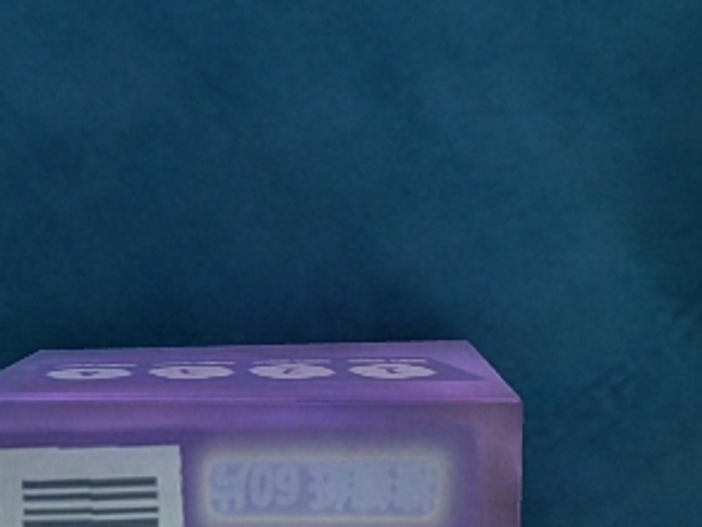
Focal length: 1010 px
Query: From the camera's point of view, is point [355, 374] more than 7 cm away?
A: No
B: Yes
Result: B
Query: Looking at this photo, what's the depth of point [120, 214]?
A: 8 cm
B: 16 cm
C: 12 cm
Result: B
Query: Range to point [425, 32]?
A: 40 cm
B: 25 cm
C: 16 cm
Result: C
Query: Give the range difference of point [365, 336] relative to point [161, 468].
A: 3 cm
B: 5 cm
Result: B
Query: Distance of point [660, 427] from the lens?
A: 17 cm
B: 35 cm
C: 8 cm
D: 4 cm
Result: A
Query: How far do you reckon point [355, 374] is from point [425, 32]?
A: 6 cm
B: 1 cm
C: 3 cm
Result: A
